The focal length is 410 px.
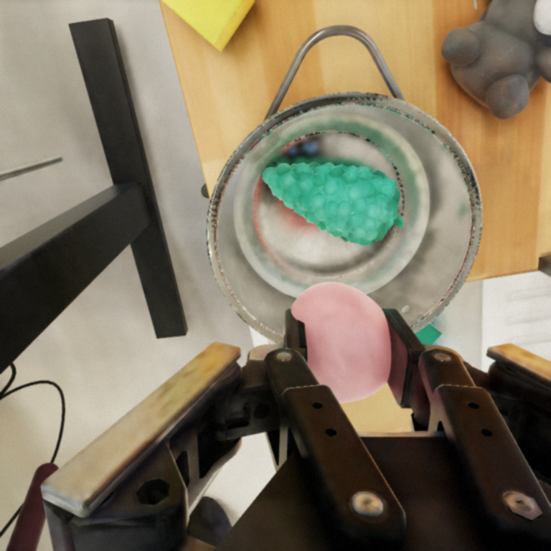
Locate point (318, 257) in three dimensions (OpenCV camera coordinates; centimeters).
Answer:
(2.8, -1.1, 26.3)

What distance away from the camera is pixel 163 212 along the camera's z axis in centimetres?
83.4

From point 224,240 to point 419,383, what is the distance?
0.122 meters

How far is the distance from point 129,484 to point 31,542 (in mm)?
328

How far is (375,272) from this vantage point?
263 mm

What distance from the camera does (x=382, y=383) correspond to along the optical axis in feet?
0.487

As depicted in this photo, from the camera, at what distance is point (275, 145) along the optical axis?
9.21 inches

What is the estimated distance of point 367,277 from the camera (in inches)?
10.42

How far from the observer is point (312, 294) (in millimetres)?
155

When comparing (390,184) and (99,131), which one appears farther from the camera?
(99,131)

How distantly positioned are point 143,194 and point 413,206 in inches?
25.13

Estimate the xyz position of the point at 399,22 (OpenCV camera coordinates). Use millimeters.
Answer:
(64, -130, 213)

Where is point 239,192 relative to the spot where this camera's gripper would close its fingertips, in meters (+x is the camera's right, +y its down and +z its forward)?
(-0.046, -0.069, 0.072)

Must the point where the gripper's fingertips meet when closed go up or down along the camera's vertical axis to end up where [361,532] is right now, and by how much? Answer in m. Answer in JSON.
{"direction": "down", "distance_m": 0.018}

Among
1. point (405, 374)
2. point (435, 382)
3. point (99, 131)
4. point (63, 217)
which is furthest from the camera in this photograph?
point (99, 131)

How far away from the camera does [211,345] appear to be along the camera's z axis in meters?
0.118

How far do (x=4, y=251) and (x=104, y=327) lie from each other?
527mm

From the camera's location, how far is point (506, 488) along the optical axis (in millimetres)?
71

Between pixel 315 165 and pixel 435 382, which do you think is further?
pixel 315 165

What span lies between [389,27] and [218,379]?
0.203 metres

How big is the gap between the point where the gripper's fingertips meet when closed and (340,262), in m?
0.102

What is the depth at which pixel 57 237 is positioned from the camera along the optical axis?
0.481m

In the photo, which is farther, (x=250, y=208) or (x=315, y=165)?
(x=250, y=208)

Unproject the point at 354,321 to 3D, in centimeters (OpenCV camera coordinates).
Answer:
(2.7, 1.6, 14.4)

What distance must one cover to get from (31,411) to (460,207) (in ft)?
3.763

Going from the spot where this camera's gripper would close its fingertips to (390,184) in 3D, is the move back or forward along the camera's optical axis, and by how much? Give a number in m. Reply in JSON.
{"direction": "forward", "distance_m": 0.047}

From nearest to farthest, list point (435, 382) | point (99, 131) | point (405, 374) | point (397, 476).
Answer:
point (397, 476) < point (435, 382) < point (405, 374) < point (99, 131)
